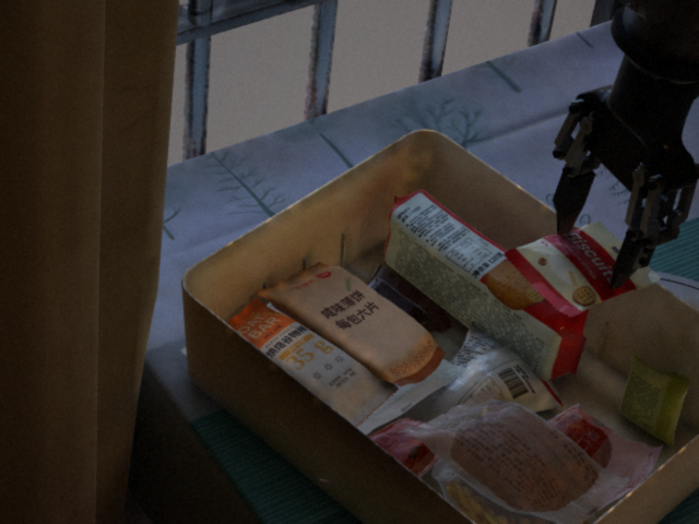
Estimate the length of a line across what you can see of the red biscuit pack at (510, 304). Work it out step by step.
True size ≈ 16.8 cm
Edge pixels: (388, 216), (580, 356)
Size in pixels = √((580 − 388)² + (356 − 216)²) = 238 px
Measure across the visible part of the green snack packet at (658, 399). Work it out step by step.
True size ≈ 4.1 cm
Edge pixels: (624, 390), (681, 406)
Size in pixels = √((681 − 624)² + (406 − 390)²) = 59 px
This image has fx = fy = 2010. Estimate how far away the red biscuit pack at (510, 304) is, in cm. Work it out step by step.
Distance = focal length × true size ÷ size in pixels = 2010 × 16.8 ÷ 238 = 141.9 cm
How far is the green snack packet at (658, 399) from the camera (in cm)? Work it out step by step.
Distance = focal length × true size ÷ size in pixels = 2010 × 4.1 ÷ 59 = 139.7 cm
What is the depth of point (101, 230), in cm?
124.2
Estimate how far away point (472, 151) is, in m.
1.570
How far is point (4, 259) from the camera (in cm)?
119.7
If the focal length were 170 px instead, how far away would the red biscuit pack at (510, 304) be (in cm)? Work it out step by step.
Distance = focal length × true size ÷ size in pixels = 170 × 16.8 ÷ 238 = 12.0 cm
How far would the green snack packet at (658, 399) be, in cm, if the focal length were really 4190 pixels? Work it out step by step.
Distance = focal length × true size ÷ size in pixels = 4190 × 4.1 ÷ 59 = 291.2 cm
